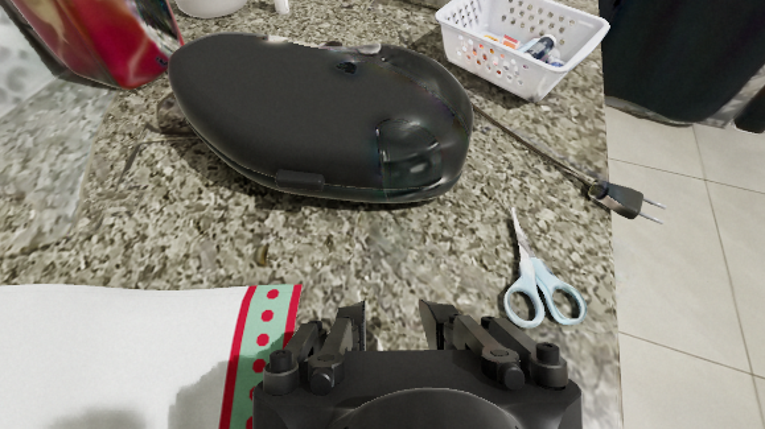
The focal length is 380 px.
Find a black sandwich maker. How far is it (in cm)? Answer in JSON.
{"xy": [332, 148], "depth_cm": 26.6}
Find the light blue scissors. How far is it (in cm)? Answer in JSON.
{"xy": [533, 271], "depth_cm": 27.2}
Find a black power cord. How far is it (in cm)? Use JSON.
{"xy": [617, 198], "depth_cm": 30.8}
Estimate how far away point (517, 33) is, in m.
0.46
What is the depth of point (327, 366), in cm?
10.9
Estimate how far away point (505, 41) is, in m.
0.45
